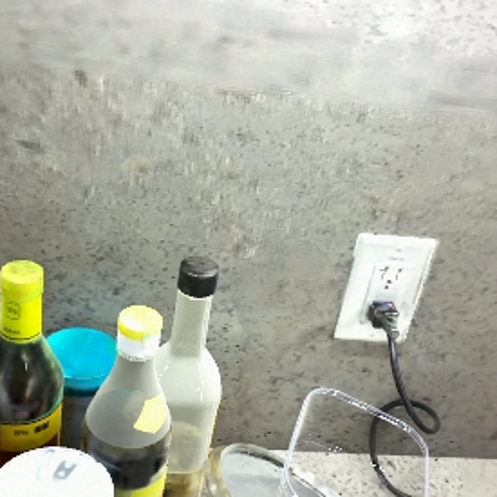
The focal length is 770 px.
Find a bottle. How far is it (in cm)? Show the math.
Pixel: (138, 450)
Endpoints: (94, 398), (166, 404)
Span in the image = √((166 - 94)² + (404 - 398)²) = 72 px
True span ≈ 5.3 cm
Depth = focal length · true span / span in the image = 770 · 5.3 / 72 = 56.7 cm
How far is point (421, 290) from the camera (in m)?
0.71
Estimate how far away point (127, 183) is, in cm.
63.5
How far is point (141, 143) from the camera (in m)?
0.62
